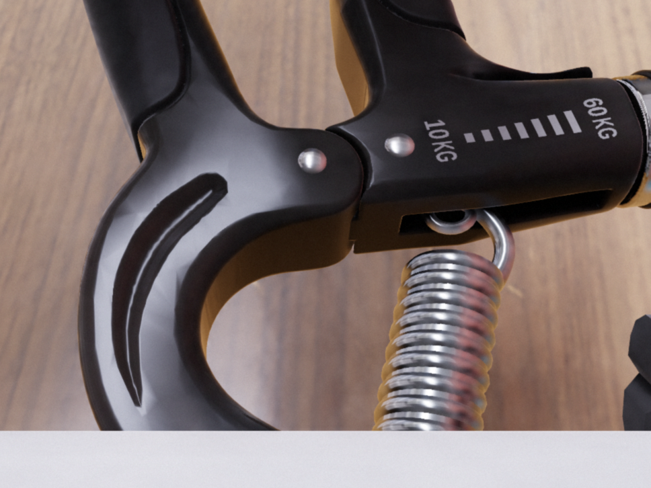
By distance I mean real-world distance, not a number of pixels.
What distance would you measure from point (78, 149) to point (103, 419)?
0.180m

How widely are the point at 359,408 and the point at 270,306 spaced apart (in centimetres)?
3.9

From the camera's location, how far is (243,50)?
287mm

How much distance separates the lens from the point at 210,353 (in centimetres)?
22.9

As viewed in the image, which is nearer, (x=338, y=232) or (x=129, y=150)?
(x=338, y=232)

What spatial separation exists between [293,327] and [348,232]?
115 millimetres

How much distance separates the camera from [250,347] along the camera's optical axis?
230mm

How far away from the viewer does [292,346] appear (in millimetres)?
231

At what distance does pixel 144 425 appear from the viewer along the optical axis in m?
0.099

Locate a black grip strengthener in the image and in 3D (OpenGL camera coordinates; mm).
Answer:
(150, 290), at (-23, -6, -108)

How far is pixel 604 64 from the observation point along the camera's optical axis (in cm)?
28.8

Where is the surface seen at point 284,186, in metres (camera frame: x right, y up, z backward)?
(-0.006, 0.008, -0.114)

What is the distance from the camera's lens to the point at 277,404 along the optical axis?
0.222 m

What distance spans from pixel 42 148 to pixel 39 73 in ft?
0.108

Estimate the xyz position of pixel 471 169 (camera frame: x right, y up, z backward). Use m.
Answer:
(0.021, 0.011, -0.117)

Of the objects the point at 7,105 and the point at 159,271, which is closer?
the point at 159,271

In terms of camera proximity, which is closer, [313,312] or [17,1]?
[313,312]

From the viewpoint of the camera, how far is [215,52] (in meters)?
0.127
